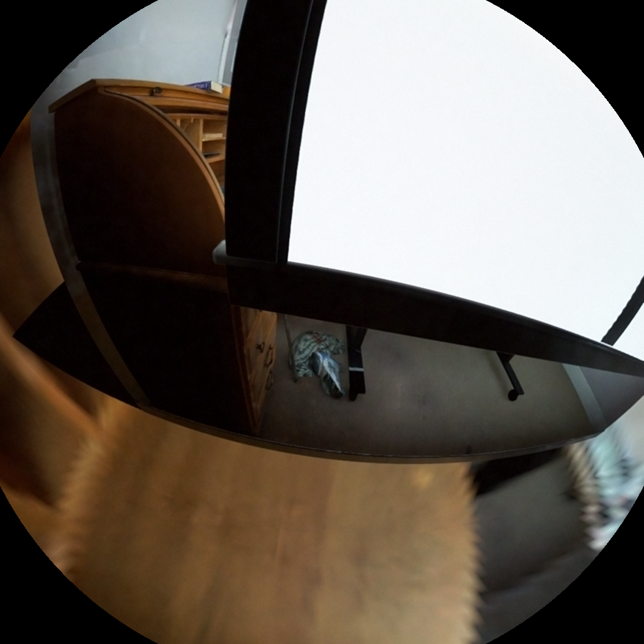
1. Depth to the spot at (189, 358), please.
0.598 m
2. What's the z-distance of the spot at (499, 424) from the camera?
1.070 m
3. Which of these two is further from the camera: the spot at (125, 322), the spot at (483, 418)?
the spot at (483, 418)
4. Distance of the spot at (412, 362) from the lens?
1.343 m
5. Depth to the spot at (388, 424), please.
1.034 m
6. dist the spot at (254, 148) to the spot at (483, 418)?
1.484 m
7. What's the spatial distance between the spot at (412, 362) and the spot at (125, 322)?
1.350 m
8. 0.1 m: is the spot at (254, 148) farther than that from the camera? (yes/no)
yes
